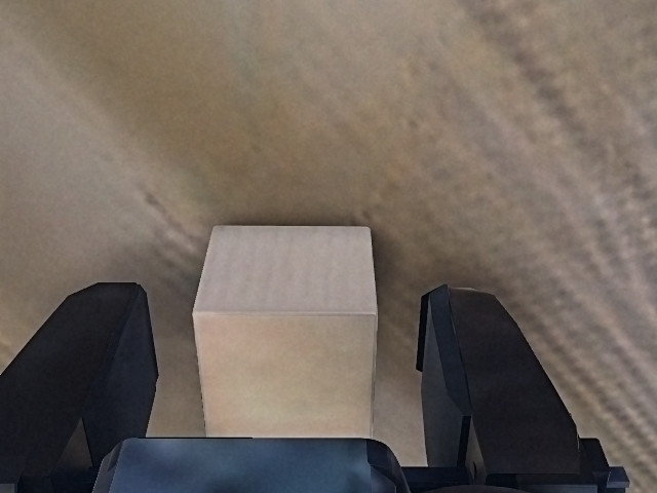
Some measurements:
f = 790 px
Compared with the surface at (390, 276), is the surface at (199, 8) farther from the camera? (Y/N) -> N
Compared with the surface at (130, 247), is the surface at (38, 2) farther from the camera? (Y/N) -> N
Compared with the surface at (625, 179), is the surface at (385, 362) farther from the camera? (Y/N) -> Y
